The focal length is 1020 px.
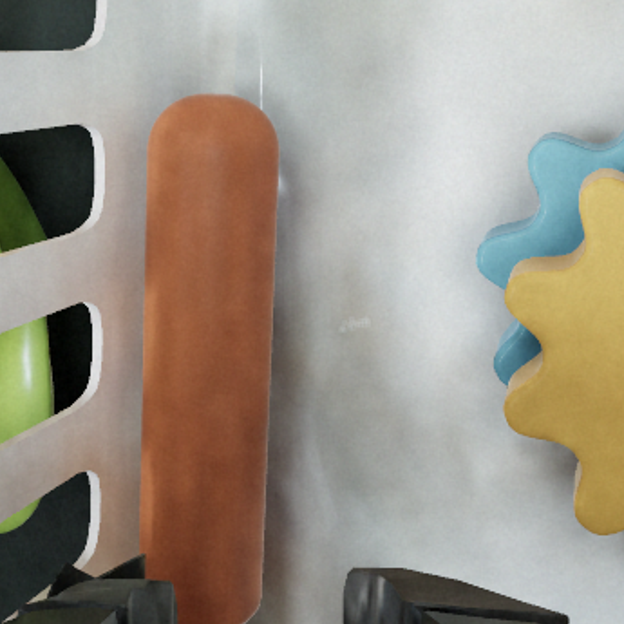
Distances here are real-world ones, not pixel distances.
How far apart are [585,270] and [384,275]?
0.114 feet

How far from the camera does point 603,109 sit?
138 millimetres

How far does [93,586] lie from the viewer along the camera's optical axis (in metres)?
0.117

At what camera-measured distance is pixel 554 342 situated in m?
0.128

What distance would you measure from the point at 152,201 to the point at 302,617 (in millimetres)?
73

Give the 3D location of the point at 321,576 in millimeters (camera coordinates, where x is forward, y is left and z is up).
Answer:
(167, -1, -41)

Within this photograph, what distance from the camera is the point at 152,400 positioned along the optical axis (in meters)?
0.148

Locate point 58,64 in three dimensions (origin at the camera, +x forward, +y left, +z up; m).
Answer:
(0.127, 0.033, 0.032)

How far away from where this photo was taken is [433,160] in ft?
0.477

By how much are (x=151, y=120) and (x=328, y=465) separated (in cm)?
5.9

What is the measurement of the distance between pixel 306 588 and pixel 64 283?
6.5 cm

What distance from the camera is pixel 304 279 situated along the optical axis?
0.155 m

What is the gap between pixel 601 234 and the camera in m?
0.123

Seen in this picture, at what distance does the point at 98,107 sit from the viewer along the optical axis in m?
0.137
